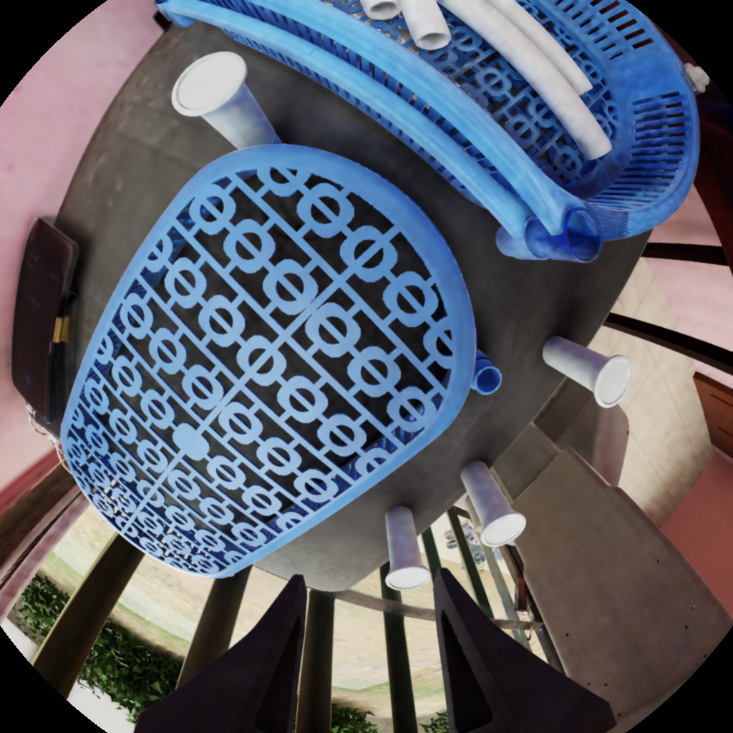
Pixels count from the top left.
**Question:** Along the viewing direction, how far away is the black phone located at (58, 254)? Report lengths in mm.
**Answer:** 136

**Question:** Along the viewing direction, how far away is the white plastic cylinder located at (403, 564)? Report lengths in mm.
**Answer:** 172

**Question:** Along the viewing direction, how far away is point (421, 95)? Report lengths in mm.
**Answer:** 75

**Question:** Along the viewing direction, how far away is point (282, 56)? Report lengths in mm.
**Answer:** 112

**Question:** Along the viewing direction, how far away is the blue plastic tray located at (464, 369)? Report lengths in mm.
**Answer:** 133

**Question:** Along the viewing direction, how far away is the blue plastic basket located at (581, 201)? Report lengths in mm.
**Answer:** 84

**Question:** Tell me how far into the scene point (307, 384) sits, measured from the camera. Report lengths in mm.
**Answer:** 133

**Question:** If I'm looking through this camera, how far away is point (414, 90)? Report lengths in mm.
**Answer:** 75

